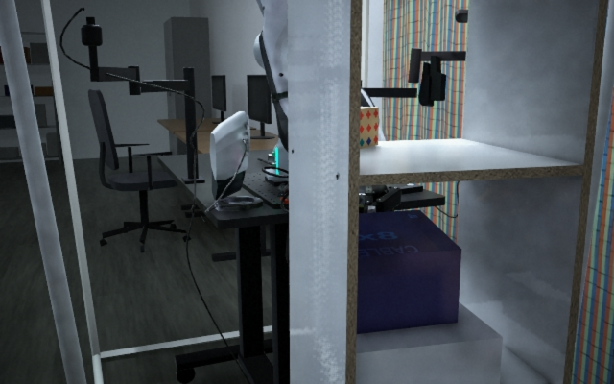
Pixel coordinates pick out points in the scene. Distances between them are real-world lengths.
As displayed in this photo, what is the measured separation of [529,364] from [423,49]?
1.905 meters

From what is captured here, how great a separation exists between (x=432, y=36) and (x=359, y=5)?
6.424 ft

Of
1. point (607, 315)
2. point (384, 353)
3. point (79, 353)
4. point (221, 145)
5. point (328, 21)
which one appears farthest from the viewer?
point (607, 315)

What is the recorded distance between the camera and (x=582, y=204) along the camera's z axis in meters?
0.715

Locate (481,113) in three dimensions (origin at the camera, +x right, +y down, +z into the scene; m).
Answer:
(0.274, -0.123, 0.920)

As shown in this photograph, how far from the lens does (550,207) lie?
76.9cm

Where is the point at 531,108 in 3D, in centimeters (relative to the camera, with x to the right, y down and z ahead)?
(30.5, -11.4, 79.7)

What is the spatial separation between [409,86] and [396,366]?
6.763 feet

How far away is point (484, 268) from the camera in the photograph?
93.5 centimetres

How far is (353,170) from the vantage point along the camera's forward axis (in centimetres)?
63.2

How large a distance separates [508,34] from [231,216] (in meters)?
0.731

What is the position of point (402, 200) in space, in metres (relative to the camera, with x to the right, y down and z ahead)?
(0.240, 0.021, 1.473)

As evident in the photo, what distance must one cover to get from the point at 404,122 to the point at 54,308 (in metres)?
1.979

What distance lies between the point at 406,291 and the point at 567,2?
414mm

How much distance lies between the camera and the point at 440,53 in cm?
170.4

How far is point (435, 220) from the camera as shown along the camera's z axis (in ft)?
8.340

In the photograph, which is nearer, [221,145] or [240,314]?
[221,145]

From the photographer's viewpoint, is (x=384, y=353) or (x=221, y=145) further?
(x=221, y=145)

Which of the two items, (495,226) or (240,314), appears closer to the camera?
(495,226)

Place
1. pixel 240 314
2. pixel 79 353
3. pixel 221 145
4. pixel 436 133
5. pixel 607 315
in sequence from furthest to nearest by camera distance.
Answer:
pixel 436 133 > pixel 240 314 > pixel 607 315 > pixel 221 145 > pixel 79 353

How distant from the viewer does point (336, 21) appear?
646 millimetres

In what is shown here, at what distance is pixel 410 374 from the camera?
0.742m

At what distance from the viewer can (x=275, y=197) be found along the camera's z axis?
4.814 ft
